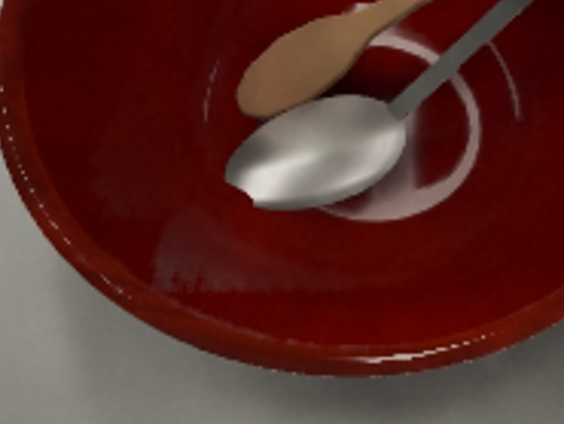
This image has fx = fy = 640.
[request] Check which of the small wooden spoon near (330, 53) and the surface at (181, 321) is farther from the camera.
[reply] small wooden spoon near (330, 53)
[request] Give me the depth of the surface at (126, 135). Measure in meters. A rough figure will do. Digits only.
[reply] 0.18
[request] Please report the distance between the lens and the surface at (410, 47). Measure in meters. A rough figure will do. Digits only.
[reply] 0.21
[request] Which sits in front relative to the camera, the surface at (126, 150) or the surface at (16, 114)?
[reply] surface at (16, 114)
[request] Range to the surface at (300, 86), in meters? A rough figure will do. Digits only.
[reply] 0.19
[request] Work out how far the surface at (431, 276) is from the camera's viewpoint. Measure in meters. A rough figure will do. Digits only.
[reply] 0.17
